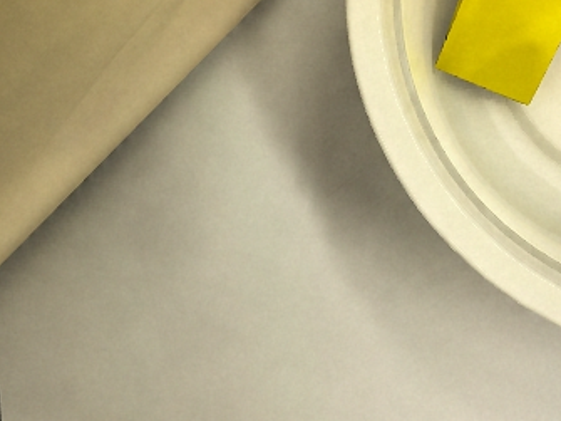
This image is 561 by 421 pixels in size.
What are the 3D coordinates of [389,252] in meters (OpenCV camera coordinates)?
(0.029, 0.011, 0.269)

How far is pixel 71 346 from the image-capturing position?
0.27 m

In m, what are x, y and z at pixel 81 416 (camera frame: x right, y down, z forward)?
(-0.053, 0.054, 0.274)

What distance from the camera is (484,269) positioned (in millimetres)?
207

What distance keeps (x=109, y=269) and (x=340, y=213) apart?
63mm

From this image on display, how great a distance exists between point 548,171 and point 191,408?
0.366 ft

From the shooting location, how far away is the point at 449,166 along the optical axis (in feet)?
0.71

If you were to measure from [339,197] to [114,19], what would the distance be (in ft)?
0.30

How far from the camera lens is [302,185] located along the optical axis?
271mm

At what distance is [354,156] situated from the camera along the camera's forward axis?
0.27 metres

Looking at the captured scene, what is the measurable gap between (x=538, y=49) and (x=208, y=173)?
91 mm

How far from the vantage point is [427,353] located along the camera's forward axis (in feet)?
0.88

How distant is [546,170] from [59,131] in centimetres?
12.4

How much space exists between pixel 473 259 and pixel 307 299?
2.83 inches

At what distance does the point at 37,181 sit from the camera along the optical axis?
0.798ft

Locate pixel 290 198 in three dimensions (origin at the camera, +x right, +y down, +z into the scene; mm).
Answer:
(3, -3, 271)

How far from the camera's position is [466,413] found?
0.27m

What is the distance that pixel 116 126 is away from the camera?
0.26m
